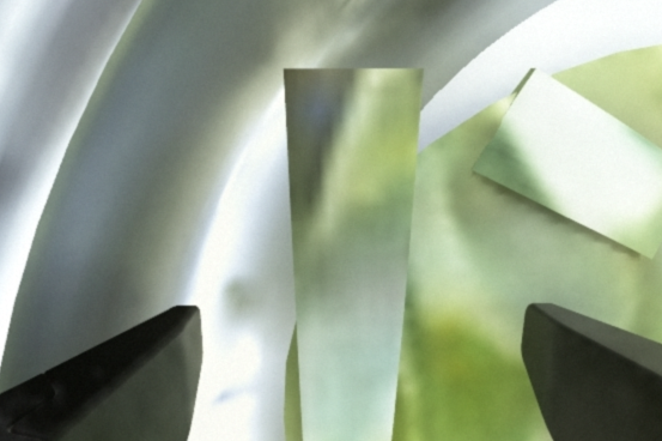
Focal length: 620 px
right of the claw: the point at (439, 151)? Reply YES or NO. YES
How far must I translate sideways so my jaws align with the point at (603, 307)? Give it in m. Probably 0.048 metres right.
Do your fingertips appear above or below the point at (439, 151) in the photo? The fingertips appear below the point at (439, 151) in the photo.
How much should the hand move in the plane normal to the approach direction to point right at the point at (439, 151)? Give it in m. It's 0.016 metres right and 0.029 metres up.
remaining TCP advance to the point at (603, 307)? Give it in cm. 0.9 centimetres or so.
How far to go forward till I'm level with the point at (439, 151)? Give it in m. 0.022 metres in the pointing direction.
